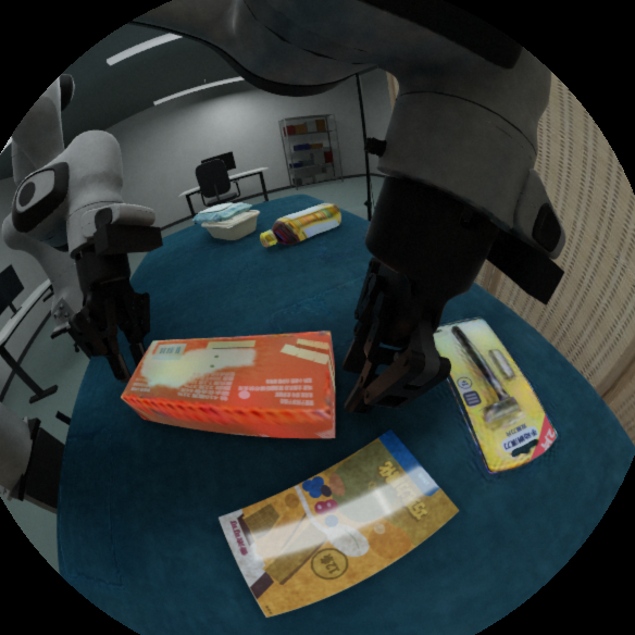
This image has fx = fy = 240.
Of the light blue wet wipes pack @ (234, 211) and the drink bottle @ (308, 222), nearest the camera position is the drink bottle.
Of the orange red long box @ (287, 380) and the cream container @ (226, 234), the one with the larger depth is the cream container.
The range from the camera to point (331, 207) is 0.548 m.
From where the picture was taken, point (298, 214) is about 0.516 m away.
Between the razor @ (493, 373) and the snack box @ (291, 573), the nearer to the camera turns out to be the snack box.
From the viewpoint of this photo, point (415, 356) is 0.106 m away.
